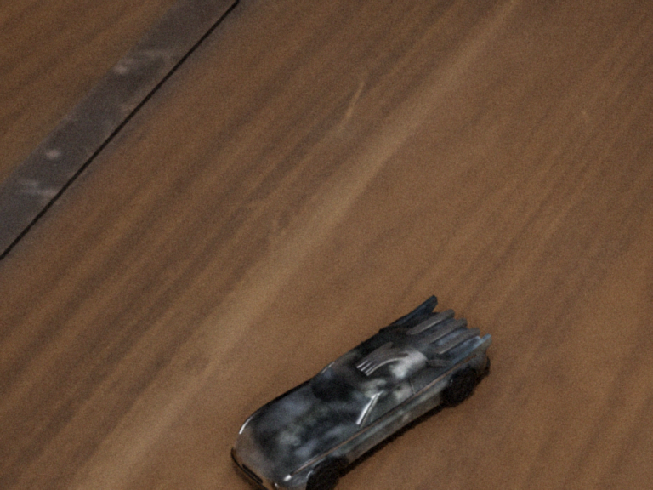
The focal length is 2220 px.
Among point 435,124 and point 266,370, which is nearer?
point 266,370

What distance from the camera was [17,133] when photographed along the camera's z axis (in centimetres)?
68.7

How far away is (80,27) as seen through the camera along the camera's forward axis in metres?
0.729

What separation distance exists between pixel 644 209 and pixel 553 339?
0.061m

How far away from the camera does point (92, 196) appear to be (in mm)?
662

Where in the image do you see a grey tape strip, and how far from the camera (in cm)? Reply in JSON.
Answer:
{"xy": [42, 171], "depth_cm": 66.8}

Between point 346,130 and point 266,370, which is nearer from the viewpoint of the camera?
point 266,370

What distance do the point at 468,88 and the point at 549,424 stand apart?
0.148 meters

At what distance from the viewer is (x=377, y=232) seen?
0.643 meters

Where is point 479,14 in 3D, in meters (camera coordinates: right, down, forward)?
(0.050, -0.075, 0.724)

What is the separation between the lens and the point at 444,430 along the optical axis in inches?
22.86

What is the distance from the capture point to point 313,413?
57.0 cm

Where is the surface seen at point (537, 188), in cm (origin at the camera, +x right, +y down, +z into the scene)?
(6.2, -1.7, 65.4)

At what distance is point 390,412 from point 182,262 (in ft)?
0.315

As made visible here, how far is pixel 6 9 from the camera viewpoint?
2.424 ft

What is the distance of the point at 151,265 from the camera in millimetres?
636

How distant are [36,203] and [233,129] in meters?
0.067

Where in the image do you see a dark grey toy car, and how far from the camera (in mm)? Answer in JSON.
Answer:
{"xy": [365, 414], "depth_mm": 567}

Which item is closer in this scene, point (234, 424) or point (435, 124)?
point (234, 424)
